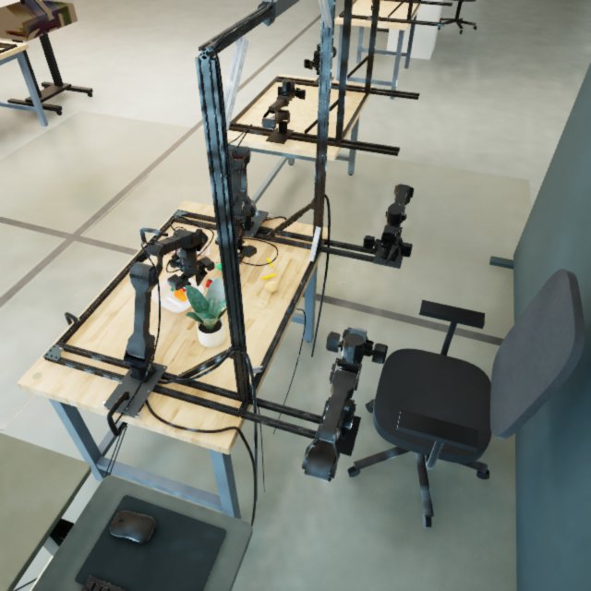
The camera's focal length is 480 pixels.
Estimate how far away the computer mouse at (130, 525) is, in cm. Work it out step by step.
Actual size ≈ 11.0 cm
Opposite edges: (112, 521), (153, 531)
Apparent size = √((153 − 112)² + (531 − 521)²) = 42 px
Depth = focal length × actual size / apparent size = 480 × 11.0 / 42 = 125.7 cm
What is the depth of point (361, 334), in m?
1.431
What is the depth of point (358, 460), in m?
2.175
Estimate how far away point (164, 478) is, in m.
2.013
